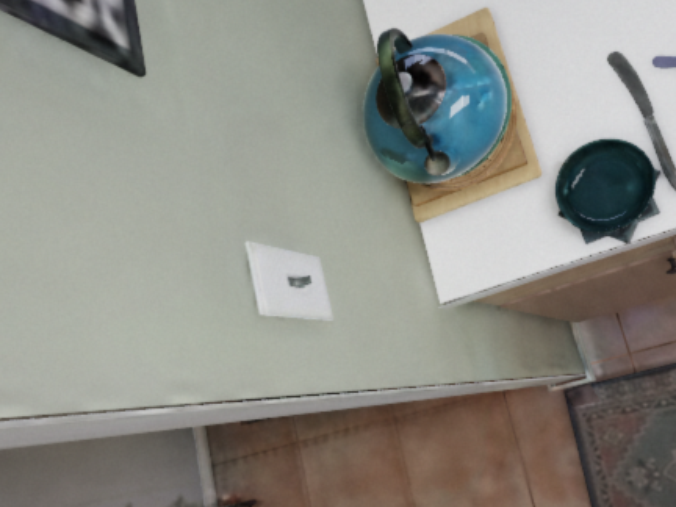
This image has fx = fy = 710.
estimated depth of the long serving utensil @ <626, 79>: 94.3 cm
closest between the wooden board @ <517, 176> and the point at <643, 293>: the wooden board @ <517, 176>
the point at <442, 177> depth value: 97.6 cm
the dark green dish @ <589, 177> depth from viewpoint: 94.1 cm
